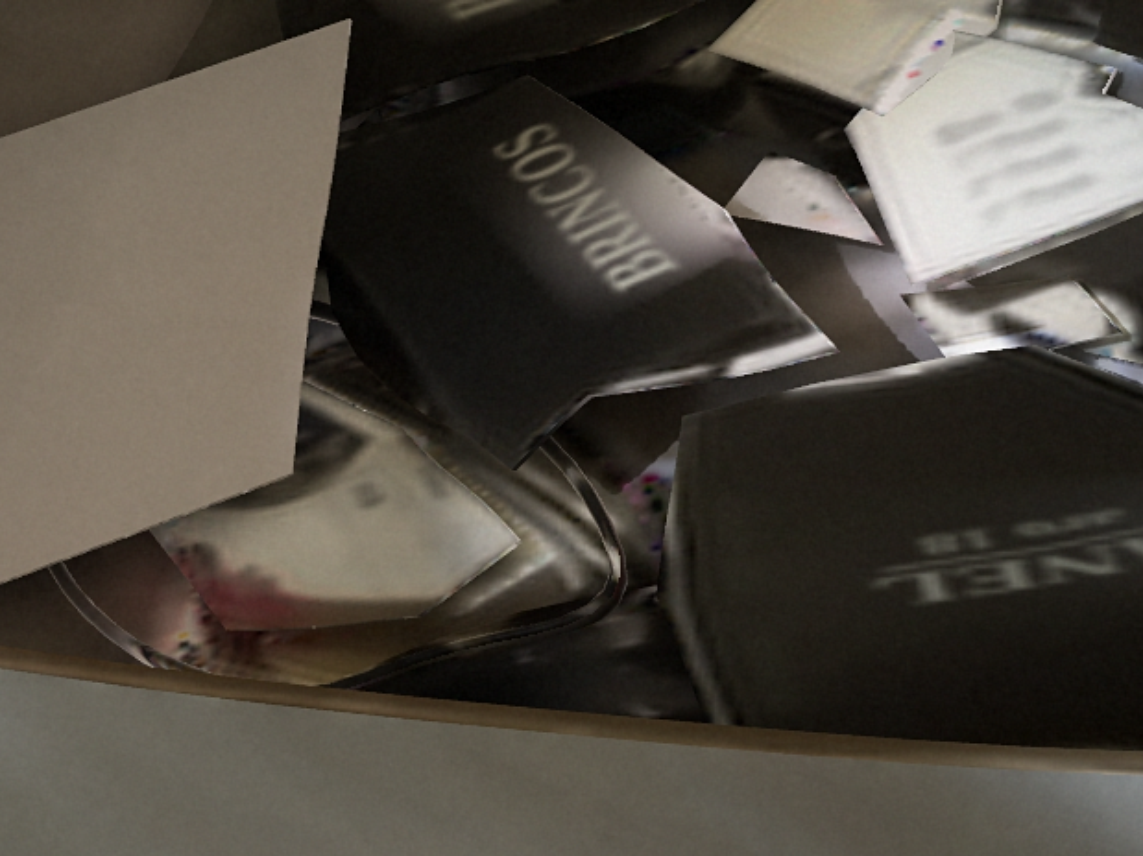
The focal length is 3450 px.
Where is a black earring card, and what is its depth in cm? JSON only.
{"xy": [484, 307], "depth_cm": 42.8}
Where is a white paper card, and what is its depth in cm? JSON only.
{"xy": [96, 323], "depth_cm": 45.0}
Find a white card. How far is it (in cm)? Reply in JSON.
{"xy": [962, 202], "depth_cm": 43.6}
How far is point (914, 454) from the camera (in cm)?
40.4
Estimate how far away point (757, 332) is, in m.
0.414
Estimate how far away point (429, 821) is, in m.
0.306
